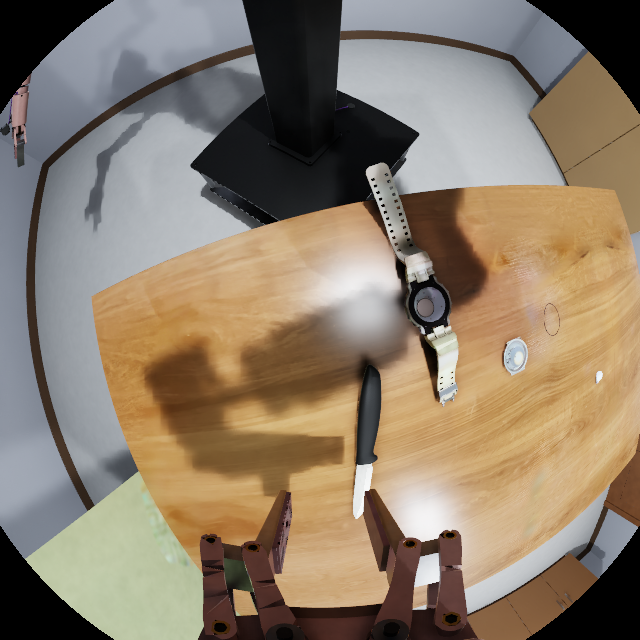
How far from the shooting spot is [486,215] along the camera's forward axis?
268 millimetres

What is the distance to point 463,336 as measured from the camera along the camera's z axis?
0.266 metres

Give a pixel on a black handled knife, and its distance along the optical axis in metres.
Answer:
(372, 415), 0.253 metres

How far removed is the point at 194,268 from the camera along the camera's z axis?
10.56 inches

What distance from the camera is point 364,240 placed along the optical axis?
0.879 feet

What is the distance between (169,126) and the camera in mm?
1030

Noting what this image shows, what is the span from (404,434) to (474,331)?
5.58 inches

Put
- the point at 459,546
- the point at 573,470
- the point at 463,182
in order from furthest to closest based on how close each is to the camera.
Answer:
1. the point at 463,182
2. the point at 573,470
3. the point at 459,546

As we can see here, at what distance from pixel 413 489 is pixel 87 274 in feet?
5.378

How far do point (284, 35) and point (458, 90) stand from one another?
1521 millimetres

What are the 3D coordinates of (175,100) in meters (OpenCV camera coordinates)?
(-0.891, -1.353, 1.034)

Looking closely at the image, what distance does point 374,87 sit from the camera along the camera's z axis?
3.374ft

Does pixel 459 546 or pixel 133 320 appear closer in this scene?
pixel 459 546

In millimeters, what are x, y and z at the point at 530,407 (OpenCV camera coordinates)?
(288, 120, 263)

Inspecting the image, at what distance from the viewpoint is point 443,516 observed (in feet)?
0.856

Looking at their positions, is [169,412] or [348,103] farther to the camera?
[348,103]

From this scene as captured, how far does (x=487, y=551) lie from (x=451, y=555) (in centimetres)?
44.0

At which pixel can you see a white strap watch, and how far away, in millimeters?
(437, 303), 250 millimeters

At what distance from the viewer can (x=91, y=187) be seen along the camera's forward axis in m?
1.027
